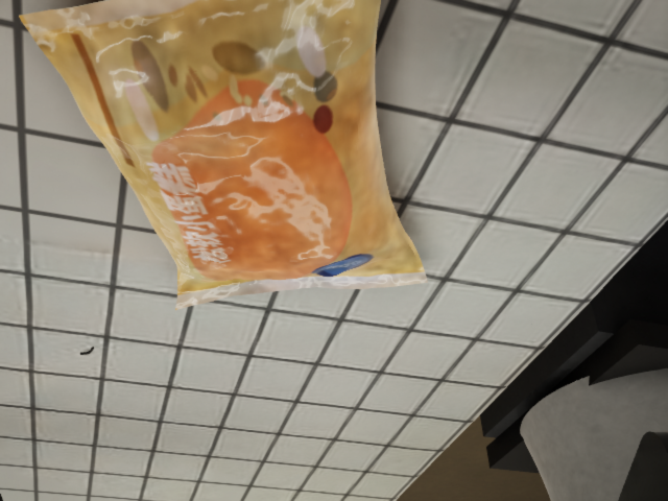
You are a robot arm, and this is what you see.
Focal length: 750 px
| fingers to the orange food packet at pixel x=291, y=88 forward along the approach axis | 14.4 cm. |
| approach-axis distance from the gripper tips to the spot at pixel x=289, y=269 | 16.6 cm. |
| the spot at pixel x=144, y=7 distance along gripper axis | 15.1 cm. |
